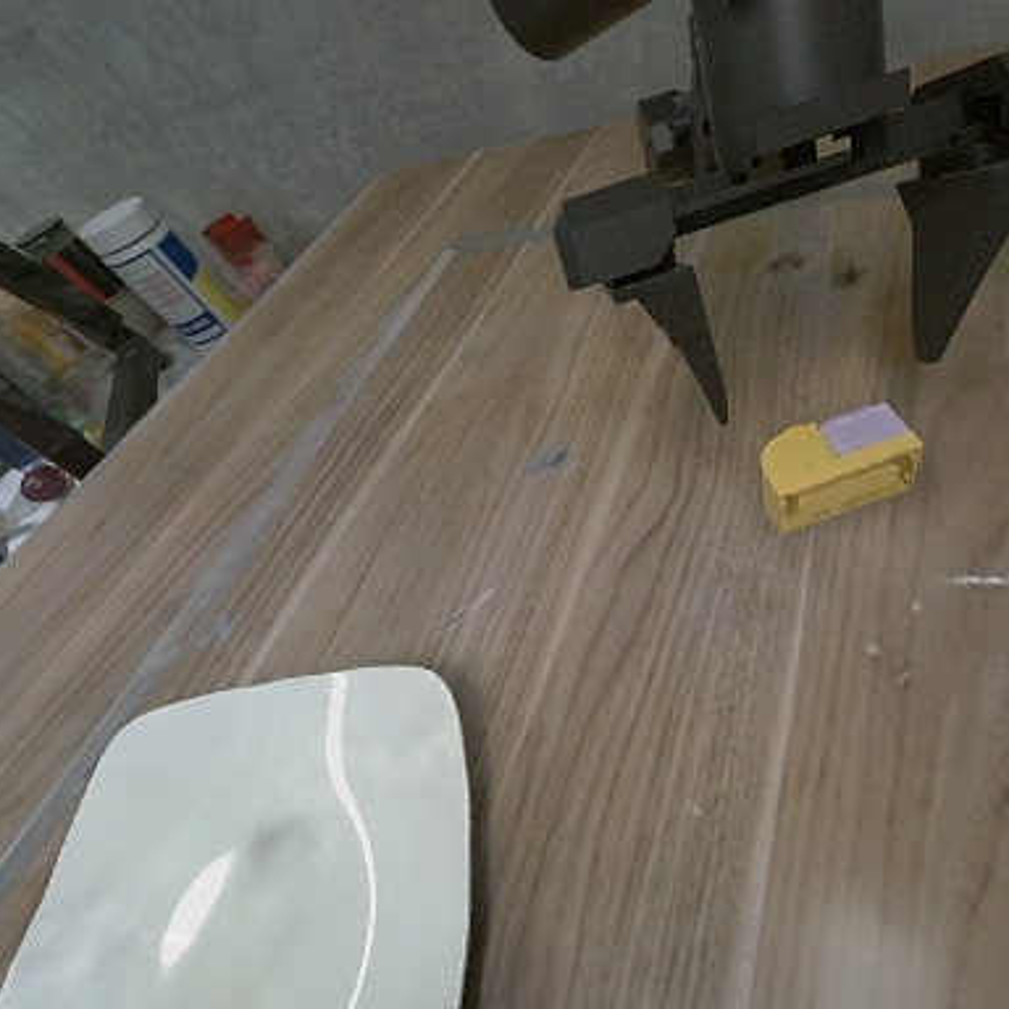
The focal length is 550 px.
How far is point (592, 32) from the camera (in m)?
0.22
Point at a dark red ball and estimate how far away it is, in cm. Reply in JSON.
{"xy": [51, 482], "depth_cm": 75.7}
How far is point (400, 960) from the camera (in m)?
0.20
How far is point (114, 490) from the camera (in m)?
0.48
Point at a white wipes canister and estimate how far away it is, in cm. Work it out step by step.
Location: (195, 300)
Endpoints: (139, 295), (187, 247)
Size in pixels = √((187 - 139)² + (295 - 247)²) = 68 px
Actual size ≈ 10.1 cm
Distance = focal length × actual size / size in pixels = 550 × 10.1 / 68 = 81.7 cm
